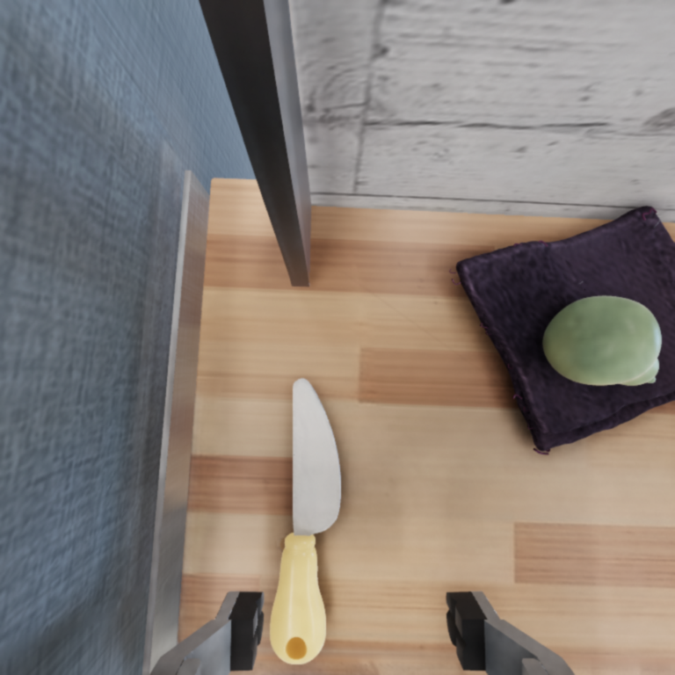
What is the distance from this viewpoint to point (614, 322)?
124 millimetres

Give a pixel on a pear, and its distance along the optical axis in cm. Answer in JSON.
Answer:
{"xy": [616, 337], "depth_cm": 12.3}

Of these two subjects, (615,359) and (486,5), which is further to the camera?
(615,359)

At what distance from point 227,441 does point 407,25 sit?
0.585 ft

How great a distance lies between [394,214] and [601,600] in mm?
232

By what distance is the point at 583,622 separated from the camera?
164 millimetres

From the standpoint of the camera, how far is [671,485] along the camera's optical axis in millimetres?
170

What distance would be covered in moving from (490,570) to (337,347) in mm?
141

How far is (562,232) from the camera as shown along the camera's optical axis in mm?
180

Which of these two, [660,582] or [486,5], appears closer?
[486,5]

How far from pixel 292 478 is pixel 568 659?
16.8cm

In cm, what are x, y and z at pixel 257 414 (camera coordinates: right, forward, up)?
(-4.3, 17.0, -4.1)

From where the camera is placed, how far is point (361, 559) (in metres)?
0.17

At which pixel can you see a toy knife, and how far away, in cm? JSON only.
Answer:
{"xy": [300, 571], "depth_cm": 15.0}

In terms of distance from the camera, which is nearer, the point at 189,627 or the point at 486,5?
the point at 486,5

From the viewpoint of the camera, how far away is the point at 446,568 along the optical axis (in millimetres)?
165

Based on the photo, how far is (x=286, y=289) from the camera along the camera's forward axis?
0.18 metres

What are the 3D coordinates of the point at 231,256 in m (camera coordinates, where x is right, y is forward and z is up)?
(-0.059, 0.177, 0.045)

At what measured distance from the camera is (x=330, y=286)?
0.578ft
